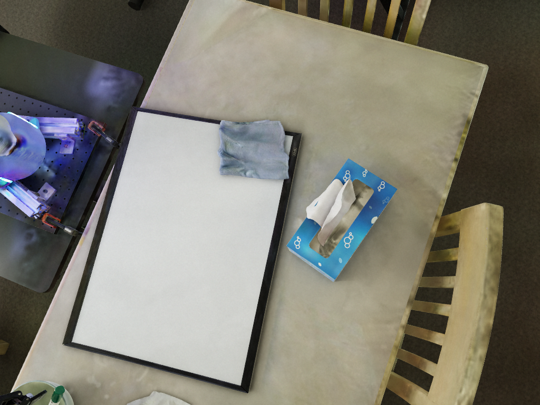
**So how far away from us is the blue tissue box at (370, 204) in this picture?**
89.3 cm

**So how far away from us is the chair at (460, 345) in this picture?**
81.3 cm

**So how far away from us is the spot at (292, 215) in this picture?**
100.2 cm

